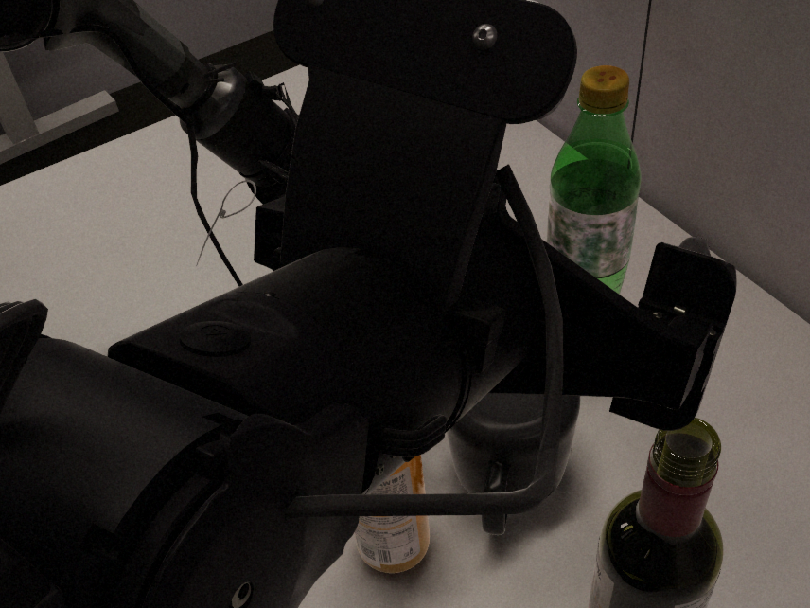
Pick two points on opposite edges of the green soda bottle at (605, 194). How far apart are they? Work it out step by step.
Real size: about 6.0 cm
Edge pixels: (549, 186), (637, 199)
Size in the image = sqrt((637 - 549)^2 + (199 - 186)^2) = 89 px
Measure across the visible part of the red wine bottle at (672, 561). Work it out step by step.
Real size: about 6.0 cm
Edge pixels: (597, 548), (720, 570)
Size in the image = sqrt((720 - 597)^2 + (570 - 548)^2) = 125 px
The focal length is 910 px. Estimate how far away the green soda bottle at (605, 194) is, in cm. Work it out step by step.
Depth = focal length * real size / size in the image = 910 * 6.0 / 89 = 61.3 cm
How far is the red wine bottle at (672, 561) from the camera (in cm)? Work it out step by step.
Depth = focal length * real size / size in the image = 910 * 6.0 / 125 = 43.7 cm
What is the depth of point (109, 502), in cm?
13.3
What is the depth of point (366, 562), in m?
0.630
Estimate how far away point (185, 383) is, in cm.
17.2
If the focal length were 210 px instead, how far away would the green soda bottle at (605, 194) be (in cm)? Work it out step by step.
Depth = focal length * real size / size in the image = 210 * 6.0 / 89 = 14.2 cm
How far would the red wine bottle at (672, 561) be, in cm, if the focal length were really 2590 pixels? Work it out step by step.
Depth = focal length * real size / size in the image = 2590 * 6.0 / 125 = 124.3 cm
